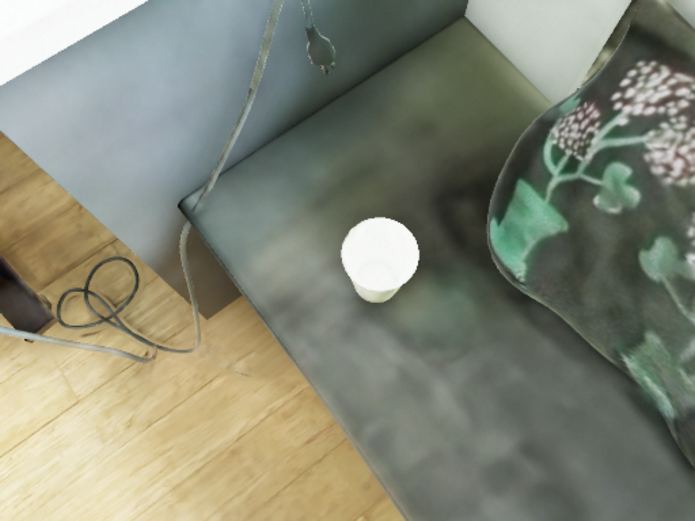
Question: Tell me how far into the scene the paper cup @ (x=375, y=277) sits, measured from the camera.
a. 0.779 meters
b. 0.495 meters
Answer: a. 0.779 meters

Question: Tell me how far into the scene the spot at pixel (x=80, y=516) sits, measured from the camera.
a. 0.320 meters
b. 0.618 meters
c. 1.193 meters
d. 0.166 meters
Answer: c. 1.193 meters

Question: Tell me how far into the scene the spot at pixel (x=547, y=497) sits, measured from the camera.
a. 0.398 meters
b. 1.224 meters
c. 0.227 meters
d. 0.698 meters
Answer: d. 0.698 meters

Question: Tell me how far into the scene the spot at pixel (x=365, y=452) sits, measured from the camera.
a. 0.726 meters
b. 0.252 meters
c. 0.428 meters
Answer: a. 0.726 meters

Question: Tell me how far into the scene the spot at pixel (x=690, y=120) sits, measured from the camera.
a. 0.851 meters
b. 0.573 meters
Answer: b. 0.573 meters

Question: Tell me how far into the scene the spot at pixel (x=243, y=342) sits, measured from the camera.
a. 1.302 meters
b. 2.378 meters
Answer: a. 1.302 meters

